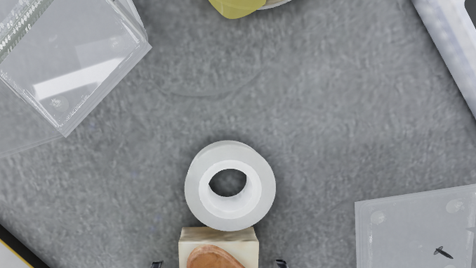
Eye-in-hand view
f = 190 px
| wrist frame vert delta from the gripper's centerline to the point at <371, 98> | Up 114mm. |
| required vertical gripper shift to the point at <323, 164>, wrist frame | Up 71mm. |
| the point at <88, 257> lateral displacement from the gripper axis | Left 97mm. |
